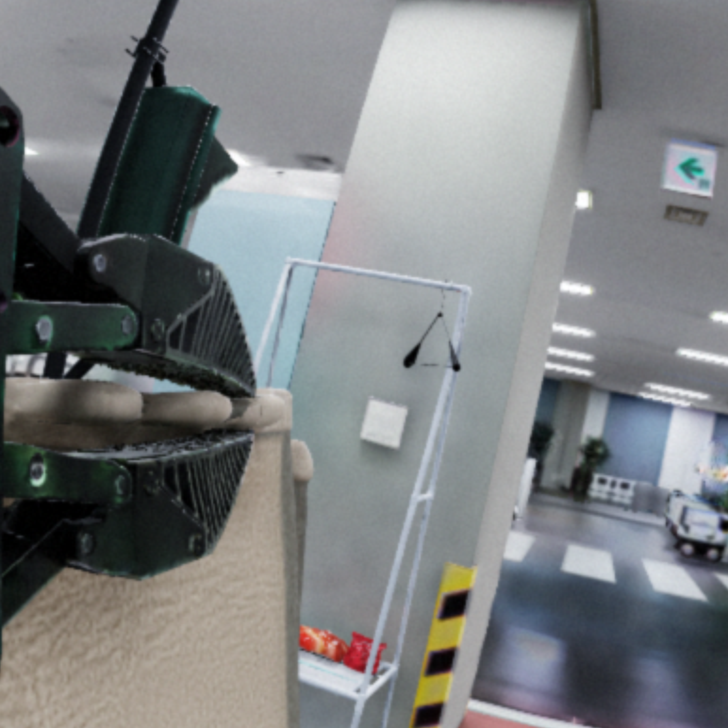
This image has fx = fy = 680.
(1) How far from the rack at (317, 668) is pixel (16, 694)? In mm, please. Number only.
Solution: 1715
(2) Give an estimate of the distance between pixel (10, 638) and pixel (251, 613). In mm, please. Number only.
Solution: 105
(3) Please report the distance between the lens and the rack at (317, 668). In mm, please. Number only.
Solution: 1709
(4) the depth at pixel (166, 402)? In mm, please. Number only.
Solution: 169
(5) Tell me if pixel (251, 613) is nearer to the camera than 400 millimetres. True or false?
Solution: true
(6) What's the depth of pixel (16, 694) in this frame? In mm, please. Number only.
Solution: 158
